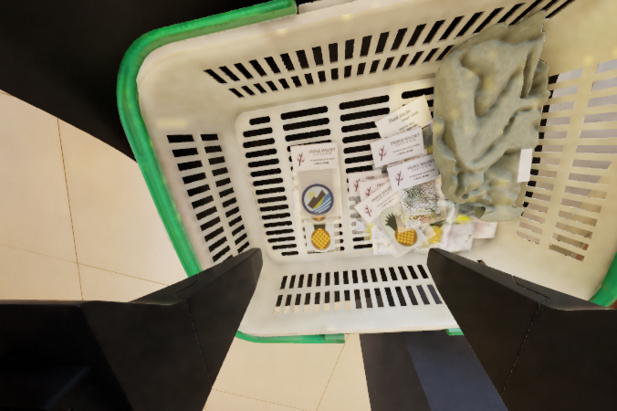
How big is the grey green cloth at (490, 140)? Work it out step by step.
Physical span ≈ 18.7 cm
Opposite edges: (489, 222), (493, 24)
Span in pixels = √((493 - 489)² + (222 - 24)²) = 198 px
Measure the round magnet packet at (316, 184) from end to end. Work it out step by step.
Physical span ≈ 9.7 cm
Opposite edges: (313, 144), (320, 217)
Span in pixels = √((320 - 313)² + (217 - 144)²) = 73 px
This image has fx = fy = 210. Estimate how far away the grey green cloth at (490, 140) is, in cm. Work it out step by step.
Distance = focal length × physical span / span in pixels = 210 × 18.7 / 198 = 19.8 cm
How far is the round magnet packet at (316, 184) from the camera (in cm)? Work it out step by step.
Distance = focal length × physical span / span in pixels = 210 × 9.7 / 73 = 27.9 cm
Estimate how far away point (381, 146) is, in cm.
25.8
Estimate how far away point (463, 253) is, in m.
0.300
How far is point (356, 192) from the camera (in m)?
0.287
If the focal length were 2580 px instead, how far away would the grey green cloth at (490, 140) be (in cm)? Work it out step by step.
Distance = focal length × physical span / span in pixels = 2580 × 18.7 / 198 = 243.7 cm
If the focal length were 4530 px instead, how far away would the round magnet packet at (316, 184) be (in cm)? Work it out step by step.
Distance = focal length × physical span / span in pixels = 4530 × 9.7 / 73 = 601.9 cm
